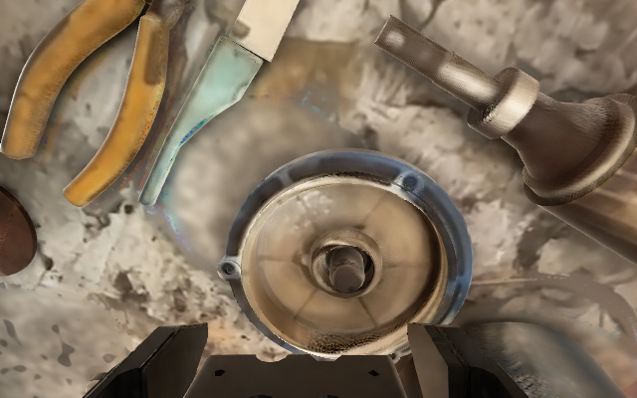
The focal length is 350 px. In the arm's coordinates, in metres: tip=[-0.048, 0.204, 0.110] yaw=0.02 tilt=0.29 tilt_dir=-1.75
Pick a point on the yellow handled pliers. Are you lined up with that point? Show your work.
Yellow handled pliers: pixel (40, 82)
Going straight down, the gripper lands at: (315, 276)
Error right in the image ≈ -0.113 m
Error up in the image ≈ 0.096 m
Image right, in the arm's axes = (cos(yaw), sin(yaw)) = (cos(0.02), sin(0.02)) = (1.000, 0.020)
Image up, in the arm's axes = (-sin(yaw), cos(yaw)) = (-0.020, 1.000)
Move = error right × image right + error up × image up = -0.113 × (1.000, 0.020) + 0.096 × (-0.020, 1.000) = (-0.115, 0.094) m
New position = tip + move = (-0.048, 0.204) + (-0.115, 0.094) = (-0.163, 0.298) m
Length of the move = √((-0.115)² + 0.094²) = 0.149 m
Lined up (within 0.02 m)? 0.149 ≥ 0.02, so no
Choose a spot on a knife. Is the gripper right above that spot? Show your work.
Knife: pixel (251, 33)
Going straight down, the gripper lands at: (315, 276)
Error right in the image ≈ -0.026 m
Error up in the image ≈ 0.115 m
Image right, in the arm's axes = (cos(yaw), sin(yaw)) = (cos(0.02), sin(0.02)) = (1.000, 0.020)
Image up, in the arm's axes = (-sin(yaw), cos(yaw)) = (-0.020, 1.000)
Move = error right × image right + error up × image up = -0.026 × (1.000, 0.020) + 0.115 × (-0.020, 1.000) = (-0.028, 0.114) m
New position = tip + move = (-0.048, 0.204) + (-0.028, 0.114) = (-0.076, 0.318) m
Length of the move = √((-0.028)² + 0.114²) = 0.117 m
Lined up (within 0.02 m)? 0.117 ≥ 0.02, so no
